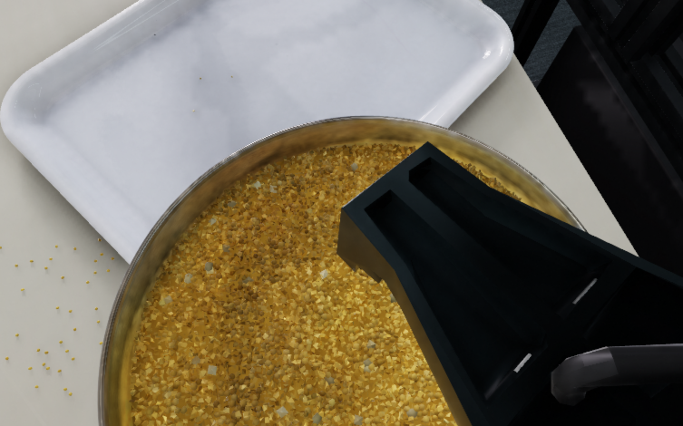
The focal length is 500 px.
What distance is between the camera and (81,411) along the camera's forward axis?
0.24 metres

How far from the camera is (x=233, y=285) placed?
0.16 metres

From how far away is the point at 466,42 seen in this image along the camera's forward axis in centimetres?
31.6

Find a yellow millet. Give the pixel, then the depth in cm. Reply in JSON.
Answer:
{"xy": [213, 350], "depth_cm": 15.8}

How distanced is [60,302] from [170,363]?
13.2 centimetres

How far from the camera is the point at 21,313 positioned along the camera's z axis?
9.91 inches

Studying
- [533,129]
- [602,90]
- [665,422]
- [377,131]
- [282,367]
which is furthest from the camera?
[602,90]

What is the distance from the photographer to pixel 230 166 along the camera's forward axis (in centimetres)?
16.8

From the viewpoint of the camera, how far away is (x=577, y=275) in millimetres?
78

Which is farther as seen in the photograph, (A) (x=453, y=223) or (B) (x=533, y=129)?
(B) (x=533, y=129)

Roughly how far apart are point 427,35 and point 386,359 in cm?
23.2

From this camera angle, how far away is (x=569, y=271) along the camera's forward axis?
0.259 ft

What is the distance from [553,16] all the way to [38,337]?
1419 millimetres

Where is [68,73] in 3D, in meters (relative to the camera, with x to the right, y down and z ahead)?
(-0.157, -0.081, 0.295)

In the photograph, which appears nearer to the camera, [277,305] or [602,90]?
[277,305]

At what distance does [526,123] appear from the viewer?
0.978ft

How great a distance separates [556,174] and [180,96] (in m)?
0.23

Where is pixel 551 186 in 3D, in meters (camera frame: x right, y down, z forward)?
(0.122, -0.016, 0.282)
